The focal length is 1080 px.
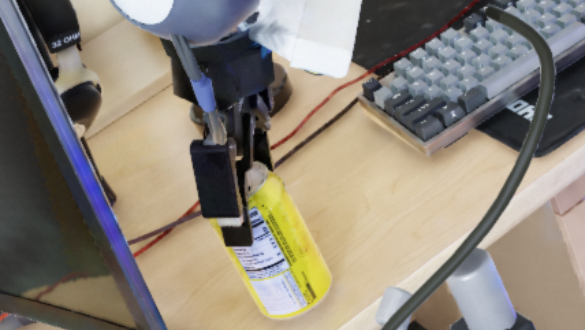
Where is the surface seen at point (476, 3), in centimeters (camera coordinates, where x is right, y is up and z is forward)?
(19.9, 17.5, 117.4)

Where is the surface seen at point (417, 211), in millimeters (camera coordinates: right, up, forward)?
(107, -40, 925)

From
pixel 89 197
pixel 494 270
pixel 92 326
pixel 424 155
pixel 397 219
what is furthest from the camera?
pixel 424 155

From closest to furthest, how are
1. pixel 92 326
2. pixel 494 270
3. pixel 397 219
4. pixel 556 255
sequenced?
pixel 494 270 → pixel 92 326 → pixel 397 219 → pixel 556 255

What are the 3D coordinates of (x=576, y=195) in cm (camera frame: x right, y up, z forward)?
(30.0, -3.2, 113.8)

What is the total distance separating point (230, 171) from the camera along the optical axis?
734mm

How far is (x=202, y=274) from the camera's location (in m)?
0.981

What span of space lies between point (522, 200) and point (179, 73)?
1.038ft

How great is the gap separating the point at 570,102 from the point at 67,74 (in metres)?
0.456

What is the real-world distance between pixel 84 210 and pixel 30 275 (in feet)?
0.448

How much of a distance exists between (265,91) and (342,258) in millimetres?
163

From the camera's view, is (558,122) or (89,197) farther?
(558,122)

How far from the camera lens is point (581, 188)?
3.737ft

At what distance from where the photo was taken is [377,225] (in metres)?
0.932

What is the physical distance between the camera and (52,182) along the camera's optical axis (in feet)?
2.151

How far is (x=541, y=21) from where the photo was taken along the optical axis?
1.028 meters

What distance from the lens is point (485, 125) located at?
981mm

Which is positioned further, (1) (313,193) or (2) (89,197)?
(1) (313,193)

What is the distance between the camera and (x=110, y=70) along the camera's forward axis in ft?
4.671

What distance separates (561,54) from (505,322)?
0.628m

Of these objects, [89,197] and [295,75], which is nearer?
[89,197]

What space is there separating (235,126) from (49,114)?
17.7 centimetres

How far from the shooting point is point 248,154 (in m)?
0.771
